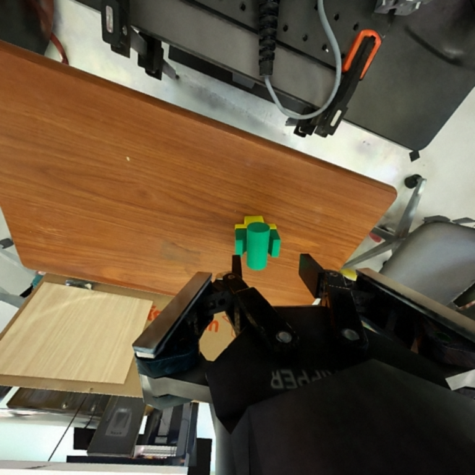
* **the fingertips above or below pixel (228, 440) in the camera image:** Above
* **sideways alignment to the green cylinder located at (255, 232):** Left 6 millimetres
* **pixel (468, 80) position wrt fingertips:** Right 281 millimetres, up 198 millimetres, forward 138 millimetres
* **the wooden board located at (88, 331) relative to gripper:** Left 319 millimetres, down 212 millimetres, forward 136 millimetres
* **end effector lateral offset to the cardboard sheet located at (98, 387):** Left 274 millimetres
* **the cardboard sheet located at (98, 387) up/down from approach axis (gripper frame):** Down 277 millimetres
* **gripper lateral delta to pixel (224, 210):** Left 49 millimetres
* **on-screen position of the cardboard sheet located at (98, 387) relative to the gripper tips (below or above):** Below
